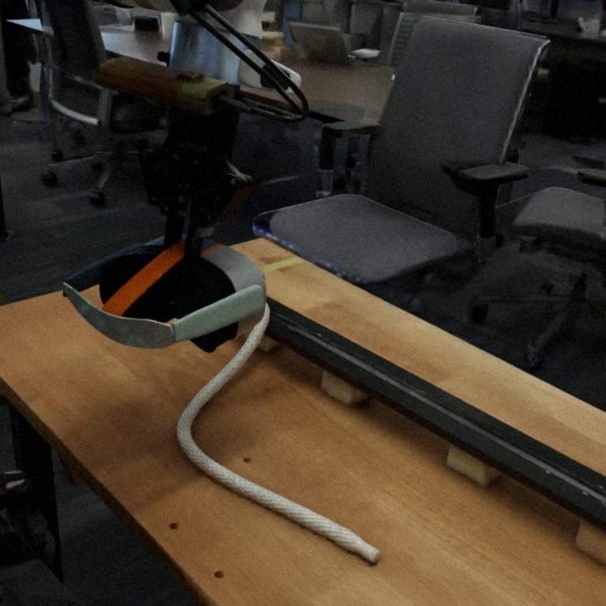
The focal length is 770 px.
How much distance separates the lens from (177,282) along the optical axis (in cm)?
84.8

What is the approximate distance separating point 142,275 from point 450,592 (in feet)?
1.42

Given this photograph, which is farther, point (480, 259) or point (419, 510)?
point (480, 259)

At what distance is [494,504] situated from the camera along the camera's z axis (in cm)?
85.7

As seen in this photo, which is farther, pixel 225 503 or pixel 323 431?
pixel 323 431

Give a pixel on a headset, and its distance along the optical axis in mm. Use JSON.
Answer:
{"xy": [209, 319], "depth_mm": 760}

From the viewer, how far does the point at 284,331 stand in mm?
1064

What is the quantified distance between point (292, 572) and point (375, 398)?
0.27 m

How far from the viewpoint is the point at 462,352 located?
1.16m

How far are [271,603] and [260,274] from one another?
0.33 m

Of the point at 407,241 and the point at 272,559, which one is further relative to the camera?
the point at 407,241

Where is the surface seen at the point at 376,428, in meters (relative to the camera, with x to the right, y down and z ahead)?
(0.092, 0.158, 0.969)

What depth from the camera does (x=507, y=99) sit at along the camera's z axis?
2136mm

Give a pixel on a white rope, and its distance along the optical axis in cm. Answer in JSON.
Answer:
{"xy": [184, 428], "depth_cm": 91.6}

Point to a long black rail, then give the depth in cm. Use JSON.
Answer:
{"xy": [519, 454], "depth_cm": 86.1}

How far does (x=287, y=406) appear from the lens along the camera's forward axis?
1.00 m

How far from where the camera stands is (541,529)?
0.83 metres

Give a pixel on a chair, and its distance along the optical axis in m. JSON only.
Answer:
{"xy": [563, 244], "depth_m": 2.349}

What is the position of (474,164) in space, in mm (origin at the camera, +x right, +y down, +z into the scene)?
(493, -398, 2222)

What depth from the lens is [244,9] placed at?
726 millimetres

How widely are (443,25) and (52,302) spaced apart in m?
1.62
